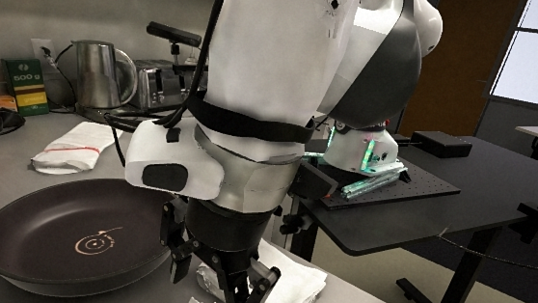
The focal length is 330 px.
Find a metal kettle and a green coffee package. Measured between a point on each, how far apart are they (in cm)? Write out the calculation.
Metal kettle: at (98, 79), depth ≈ 117.2 cm
Green coffee package: at (19, 78), depth ≈ 107.8 cm
Offset in the image plane ≈ 21.0 cm
Depth offset = 117.2 - 107.8 = 9.4 cm
Straight-line distance = √(offset in the image plane² + depth offset²) = √(21.0² + 9.4²) = 23.0 cm
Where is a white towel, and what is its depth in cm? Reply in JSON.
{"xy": [55, 159], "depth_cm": 84.6}
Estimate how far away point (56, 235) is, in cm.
60.3
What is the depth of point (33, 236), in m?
0.592
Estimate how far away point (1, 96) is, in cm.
107.5
